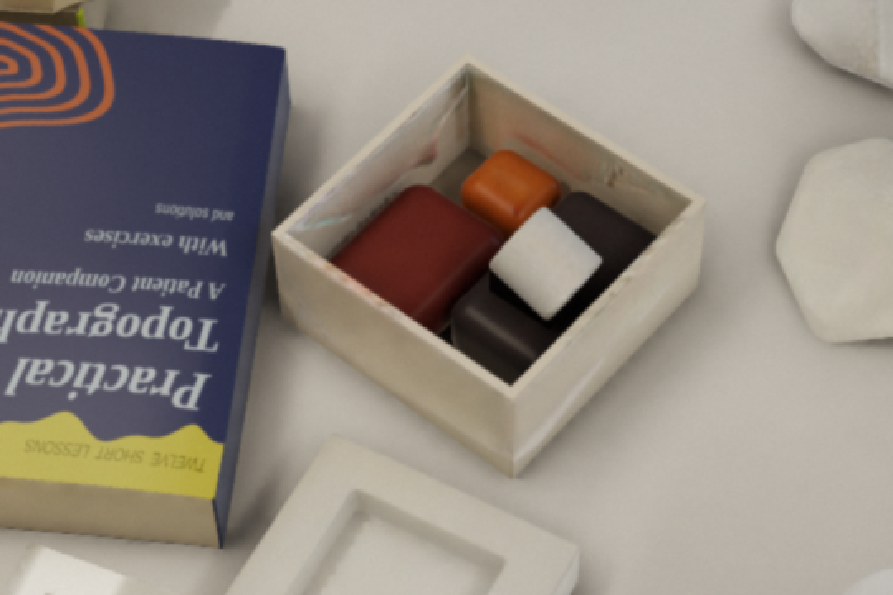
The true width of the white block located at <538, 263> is 34 mm.
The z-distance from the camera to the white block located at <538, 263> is 976 mm.
